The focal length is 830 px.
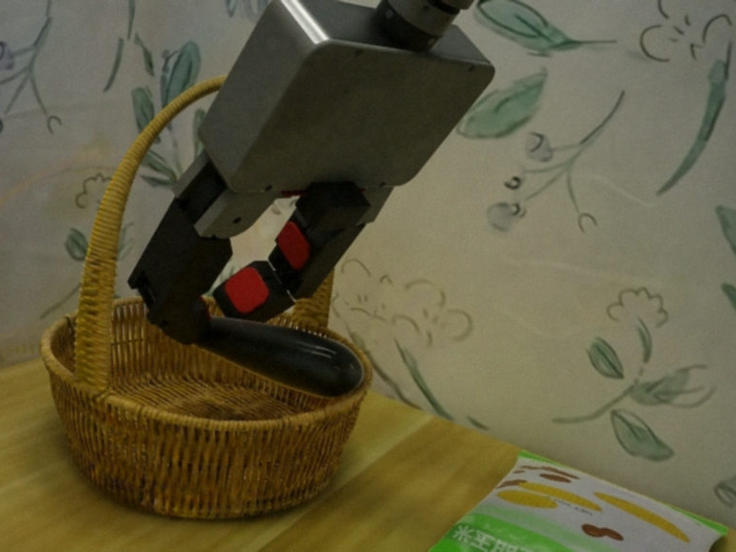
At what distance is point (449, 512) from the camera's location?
2.105ft

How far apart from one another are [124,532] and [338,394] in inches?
6.81

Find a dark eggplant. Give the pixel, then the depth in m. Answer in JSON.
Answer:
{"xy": [251, 340], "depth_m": 0.614}

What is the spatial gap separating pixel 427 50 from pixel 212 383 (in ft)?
1.31

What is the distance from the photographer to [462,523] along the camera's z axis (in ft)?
1.91

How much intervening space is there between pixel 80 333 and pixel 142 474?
104mm

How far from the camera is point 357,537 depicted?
23.09 inches

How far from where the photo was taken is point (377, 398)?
2.716 feet

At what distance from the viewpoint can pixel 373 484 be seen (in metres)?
0.66

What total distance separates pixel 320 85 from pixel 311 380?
22.8 cm

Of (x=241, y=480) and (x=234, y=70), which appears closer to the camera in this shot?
(x=234, y=70)

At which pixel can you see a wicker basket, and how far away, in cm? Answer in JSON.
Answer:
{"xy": [286, 464], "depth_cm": 58.0}

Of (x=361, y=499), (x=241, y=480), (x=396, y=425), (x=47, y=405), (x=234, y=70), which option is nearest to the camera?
(x=234, y=70)

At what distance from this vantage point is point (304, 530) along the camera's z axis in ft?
1.91

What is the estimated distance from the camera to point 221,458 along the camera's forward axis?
1.810 feet

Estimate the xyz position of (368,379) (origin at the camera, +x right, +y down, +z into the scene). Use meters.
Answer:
(0.000, 0.079, 0.630)

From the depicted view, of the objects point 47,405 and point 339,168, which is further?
point 47,405

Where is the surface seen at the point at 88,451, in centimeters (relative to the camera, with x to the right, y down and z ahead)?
(-19.4, 12.2, 57.1)

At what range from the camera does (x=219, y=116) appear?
0.48 metres
